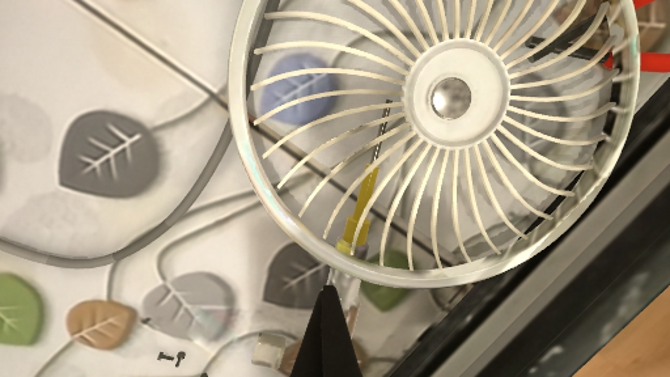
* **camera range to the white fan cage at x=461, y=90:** 6.8 inches
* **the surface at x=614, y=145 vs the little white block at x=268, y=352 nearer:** the surface at x=614, y=145
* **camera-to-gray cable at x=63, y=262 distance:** 8.4 inches
